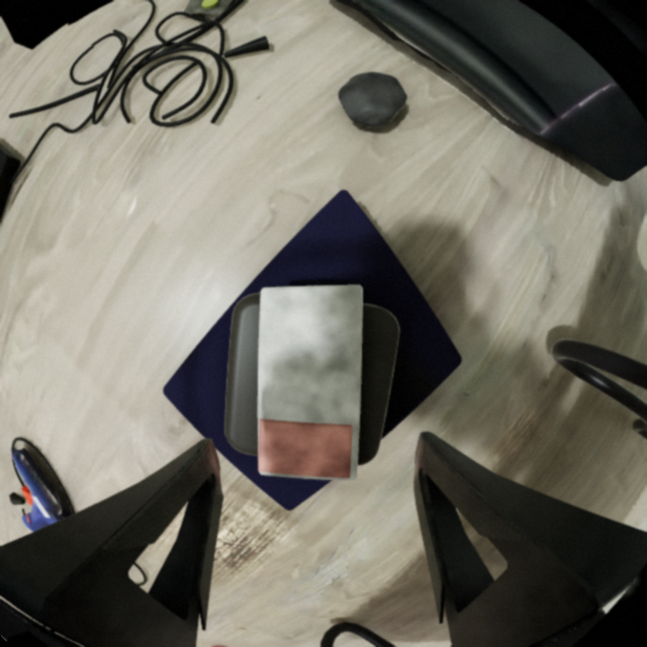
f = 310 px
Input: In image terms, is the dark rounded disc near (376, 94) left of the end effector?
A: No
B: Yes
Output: A
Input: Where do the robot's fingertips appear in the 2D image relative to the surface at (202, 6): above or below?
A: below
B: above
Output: A
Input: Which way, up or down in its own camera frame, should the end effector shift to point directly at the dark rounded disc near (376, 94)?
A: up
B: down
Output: A
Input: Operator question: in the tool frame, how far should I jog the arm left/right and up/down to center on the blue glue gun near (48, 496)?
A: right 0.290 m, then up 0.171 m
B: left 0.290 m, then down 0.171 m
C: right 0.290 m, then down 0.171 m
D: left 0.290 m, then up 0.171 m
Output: B
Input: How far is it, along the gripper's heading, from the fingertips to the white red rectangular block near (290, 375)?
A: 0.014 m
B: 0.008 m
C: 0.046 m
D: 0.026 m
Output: C
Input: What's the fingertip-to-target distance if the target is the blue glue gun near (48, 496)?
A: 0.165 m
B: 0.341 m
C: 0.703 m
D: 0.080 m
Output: B
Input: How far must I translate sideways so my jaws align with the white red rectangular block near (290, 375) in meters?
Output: left 0.010 m
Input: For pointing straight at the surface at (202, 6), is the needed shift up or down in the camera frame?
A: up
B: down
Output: A
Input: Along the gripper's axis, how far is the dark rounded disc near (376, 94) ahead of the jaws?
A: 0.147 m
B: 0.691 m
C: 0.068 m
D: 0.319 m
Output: A
